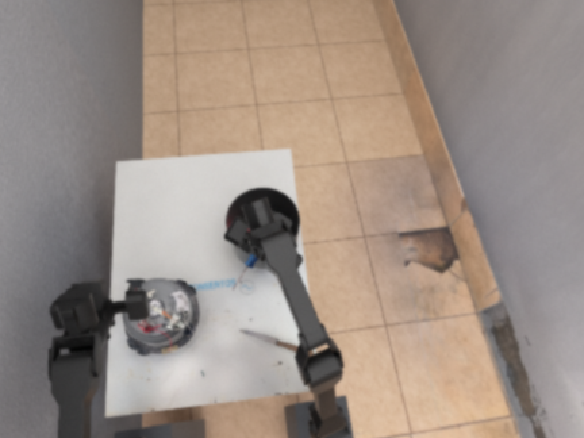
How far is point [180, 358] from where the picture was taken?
115.7 centimetres
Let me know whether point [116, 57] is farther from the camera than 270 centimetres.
no
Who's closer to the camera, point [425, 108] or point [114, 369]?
point [114, 369]
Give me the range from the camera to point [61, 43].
128.8 centimetres
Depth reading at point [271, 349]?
118.1 centimetres
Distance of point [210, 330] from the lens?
119.2 centimetres
